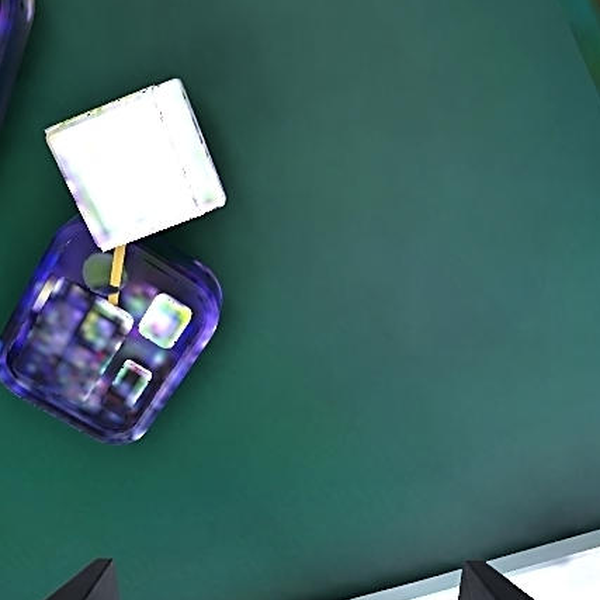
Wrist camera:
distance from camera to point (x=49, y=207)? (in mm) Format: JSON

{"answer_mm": 158}

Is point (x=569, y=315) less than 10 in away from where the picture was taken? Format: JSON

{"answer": true}

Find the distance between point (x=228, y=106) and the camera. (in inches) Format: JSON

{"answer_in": 6.0}

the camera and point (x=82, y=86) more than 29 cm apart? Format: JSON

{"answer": false}

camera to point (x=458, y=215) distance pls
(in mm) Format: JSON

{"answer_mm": 160}

